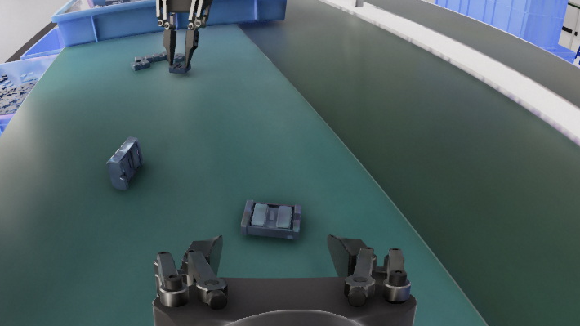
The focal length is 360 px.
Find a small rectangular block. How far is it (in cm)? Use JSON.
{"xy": [276, 216], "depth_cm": 27.6}
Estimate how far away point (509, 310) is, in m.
0.202
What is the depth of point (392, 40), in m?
0.788
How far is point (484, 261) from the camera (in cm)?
24.6
